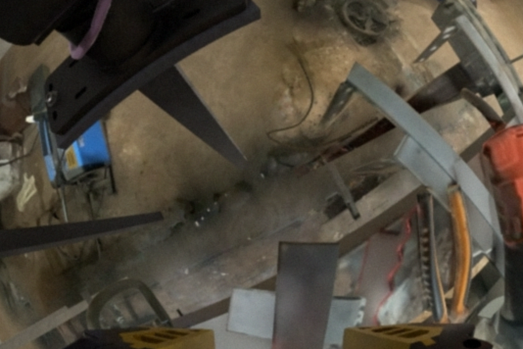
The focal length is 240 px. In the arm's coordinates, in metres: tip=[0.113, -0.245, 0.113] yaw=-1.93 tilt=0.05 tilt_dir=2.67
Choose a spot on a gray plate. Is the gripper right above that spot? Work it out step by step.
Gray plate: at (248, 302)
Going straight down, the gripper lands at: (277, 301)
Error right in the picture ≈ -0.021 m
Error up in the picture ≈ -0.004 m
Picture right, in the arm's axes = (cos(yaw), sin(yaw)) = (cos(-1.93), sin(-1.93)) = (-0.352, -0.936)
Picture up, in the arm's axes = (-sin(yaw), cos(yaw)) = (0.936, -0.352)
Move = error right · picture right + error up · picture up = -0.021 · (-0.352, -0.936) + (-0.004) · (0.936, -0.352) = (0.004, 0.021) m
New position = tip + move = (0.113, -0.245) + (0.004, 0.021) = (0.117, -0.224) m
Length of the move = √(0.004² + 0.021²) = 0.021 m
Lined up (within 0.02 m)? 0.021 ≥ 0.02, so no
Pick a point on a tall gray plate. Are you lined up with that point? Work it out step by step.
Tall gray plate: at (300, 329)
Going straight down, the gripper lands at: (277, 301)
Error right in the picture ≈ 0.017 m
Error up in the picture ≈ -0.025 m
Picture right, in the arm's axes = (cos(yaw), sin(yaw)) = (cos(-1.93), sin(-1.93)) = (-0.352, -0.936)
Picture up, in the arm's axes = (-sin(yaw), cos(yaw)) = (0.936, -0.352)
Move = error right · picture right + error up · picture up = 0.017 · (-0.352, -0.936) + (-0.025) · (0.936, -0.352) = (-0.029, -0.007) m
New position = tip + move = (0.113, -0.245) + (-0.029, -0.007) = (0.084, -0.252) m
Length of the move = √((-0.029)² + (-0.007)²) = 0.030 m
Lined up (within 0.02 m)? 0.030 ≥ 0.02, so no
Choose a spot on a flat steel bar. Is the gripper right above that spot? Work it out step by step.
Flat steel bar: at (448, 158)
Going straight down, the gripper lands at: (277, 301)
Error right in the picture ≈ 0.143 m
Error up in the picture ≈ 0.102 m
Picture right, in the arm's axes = (cos(yaw), sin(yaw)) = (cos(-1.93), sin(-1.93)) = (-0.352, -0.936)
Picture up, in the arm's axes = (-sin(yaw), cos(yaw)) = (0.936, -0.352)
Move = error right · picture right + error up · picture up = 0.143 · (-0.352, -0.936) + 0.102 · (0.936, -0.352) = (0.045, -0.170) m
New position = tip + move = (0.113, -0.245) + (0.045, -0.170) = (0.158, -0.415) m
Length of the move = √(0.045² + (-0.170)²) = 0.176 m
Lined up (within 0.02 m)? 0.176 ≥ 0.02, so no
